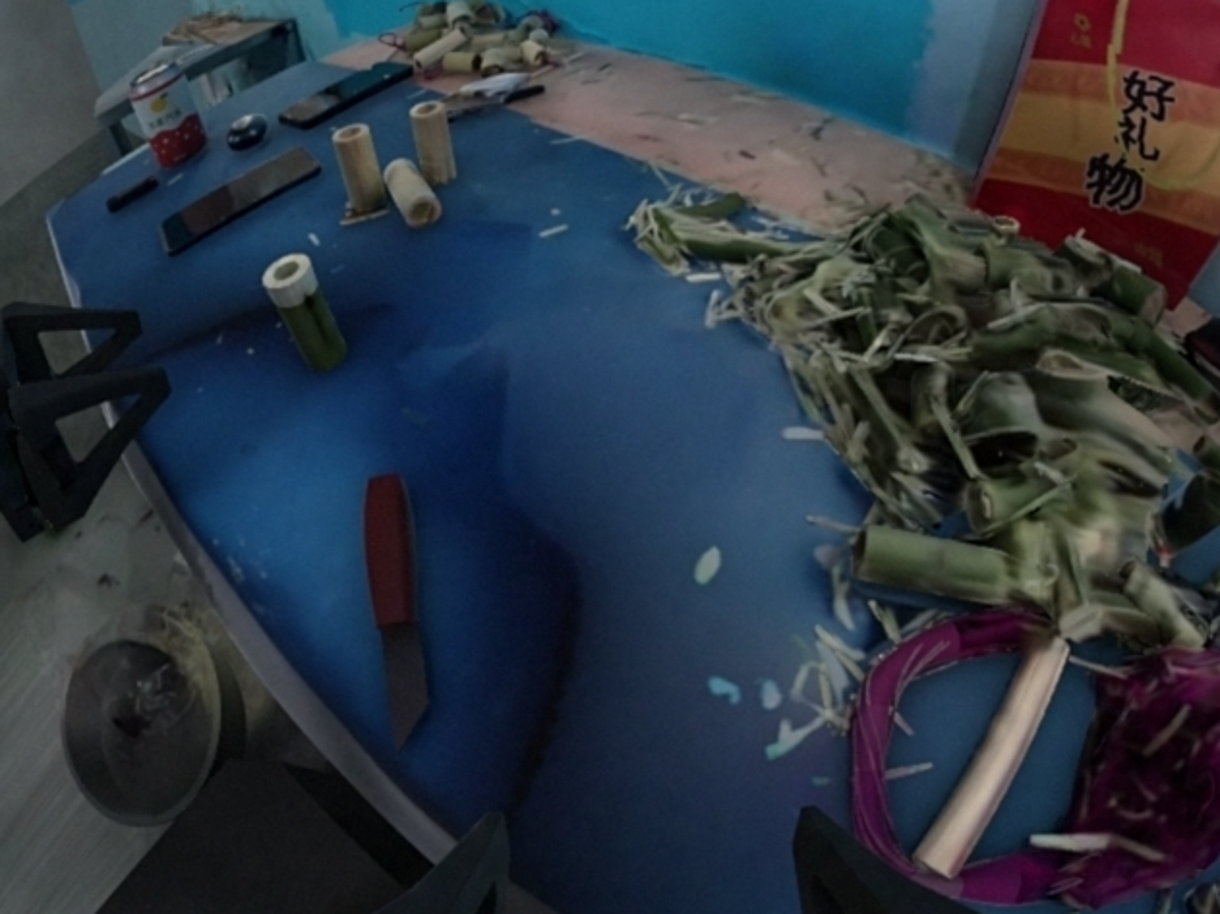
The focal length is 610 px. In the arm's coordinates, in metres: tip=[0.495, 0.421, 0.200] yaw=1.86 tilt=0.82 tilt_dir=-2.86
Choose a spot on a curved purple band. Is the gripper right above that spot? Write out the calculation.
Curved purple band: at (1048, 874)
Spot straight below the gripper: (640, 823)
Gap right in the picture ~ 0.154 m
Gap up in the picture ~ -0.048 m
Picture right, in the arm's axes = (cos(yaw), sin(yaw)) = (cos(1.86), sin(1.86)) = (-0.285, 0.958)
Picture up, in the arm's axes = (-sin(yaw), cos(yaw)) = (-0.958, -0.285)
Move = gap right * picture right + gap up * picture up = 0.154 * (-0.285, 0.958) + (-0.048) * (-0.958, -0.285) = (0.002, 0.161) m
Target = tip + move = (0.495, 0.421) + (0.002, 0.161) = (0.497, 0.582) m
Distance to move = sqrt(0.002**2 + 0.161**2) = 0.161 m
Lined up (within 0.02 m)? 0.161 >= 0.02, so no
